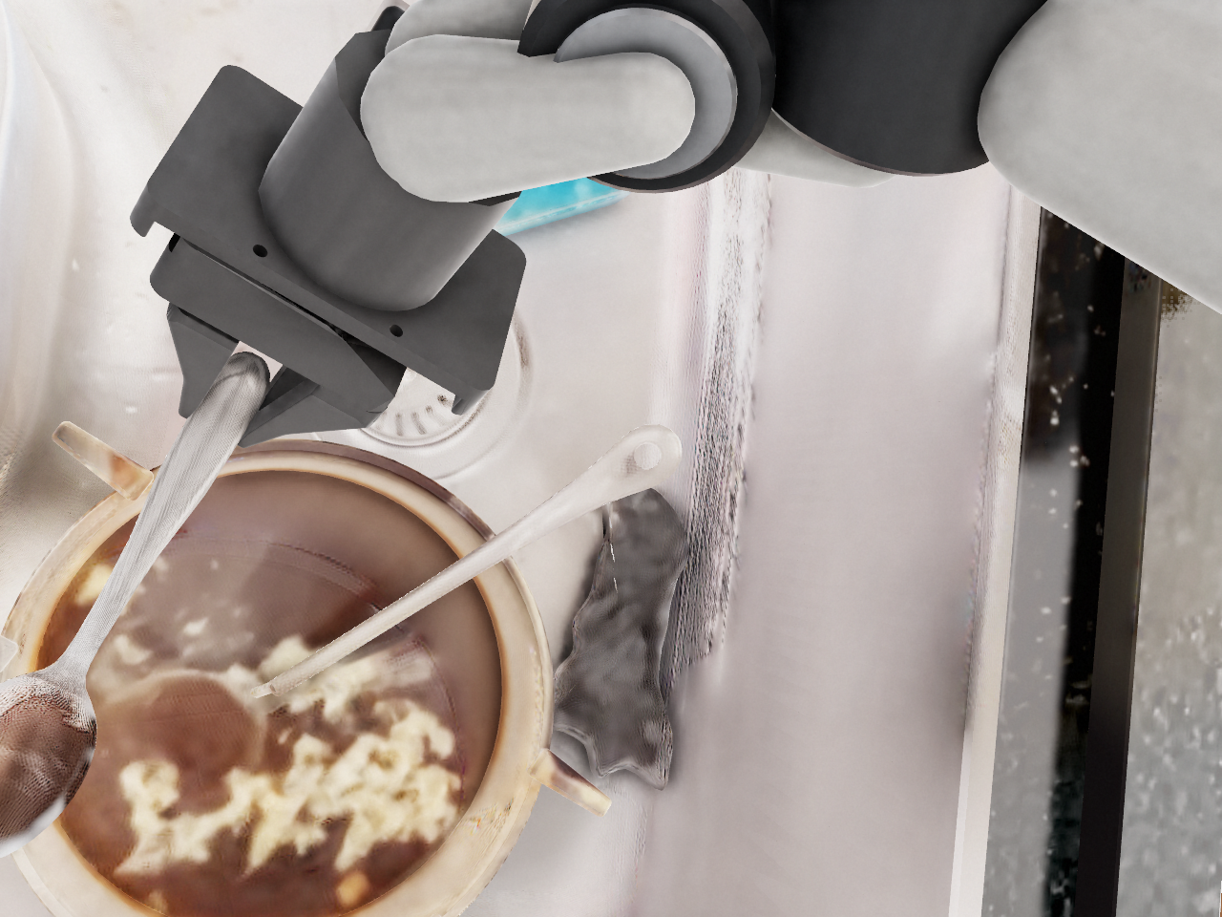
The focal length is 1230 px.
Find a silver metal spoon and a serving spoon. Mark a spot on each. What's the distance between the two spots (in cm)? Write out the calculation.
Silver metal spoon: pixel (36, 724), depth ≈ 41.3 cm
Serving spoon: pixel (574, 503), depth ≈ 51.9 cm
Gap in the image plane ≈ 19.0 cm
Depth gap = 51.9 - 41.3 = 10.6 cm
Total distance = sqrt(gap in the image plane^2 + depth gap^2) = sqrt(19.0^2 + 10.6^2) = 21.8 cm
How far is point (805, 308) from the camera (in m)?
0.589
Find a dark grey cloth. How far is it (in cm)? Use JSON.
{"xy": [619, 612], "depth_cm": 61.5}
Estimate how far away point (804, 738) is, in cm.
53.7
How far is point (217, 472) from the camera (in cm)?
40.0
